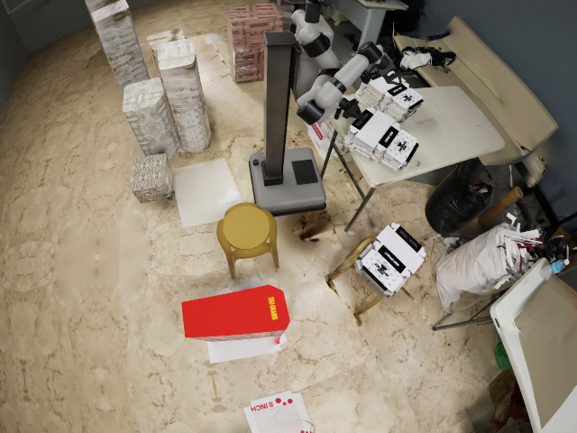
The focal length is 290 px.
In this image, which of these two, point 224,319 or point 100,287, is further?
point 100,287

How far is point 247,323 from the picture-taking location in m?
1.143

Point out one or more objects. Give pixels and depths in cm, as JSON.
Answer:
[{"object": "black garbage bag", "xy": [462, 202], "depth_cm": 167.7}, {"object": "flattened cardboard box", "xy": [375, 132], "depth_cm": 129.7}, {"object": "white woven sack", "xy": [478, 260], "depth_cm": 145.9}]

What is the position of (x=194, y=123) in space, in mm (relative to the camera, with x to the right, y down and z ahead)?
(-689, -683, 1940)

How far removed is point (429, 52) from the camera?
2.405m

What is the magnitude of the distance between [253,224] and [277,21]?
6.152ft

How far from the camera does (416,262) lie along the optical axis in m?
1.314

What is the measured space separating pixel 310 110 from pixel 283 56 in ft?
1.217

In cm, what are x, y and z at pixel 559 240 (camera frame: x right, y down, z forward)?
(206.4, 18.2, 147.8)

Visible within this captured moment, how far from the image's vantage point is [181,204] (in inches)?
78.98

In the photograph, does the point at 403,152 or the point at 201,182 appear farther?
the point at 201,182

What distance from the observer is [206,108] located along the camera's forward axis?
192.6cm

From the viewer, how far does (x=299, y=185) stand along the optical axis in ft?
6.280

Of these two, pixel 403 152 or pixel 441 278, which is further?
pixel 441 278

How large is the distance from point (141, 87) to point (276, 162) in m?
1.172

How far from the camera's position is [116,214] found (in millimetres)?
1932

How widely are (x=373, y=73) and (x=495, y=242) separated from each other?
121.7 cm

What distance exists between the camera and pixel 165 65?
58.78 inches
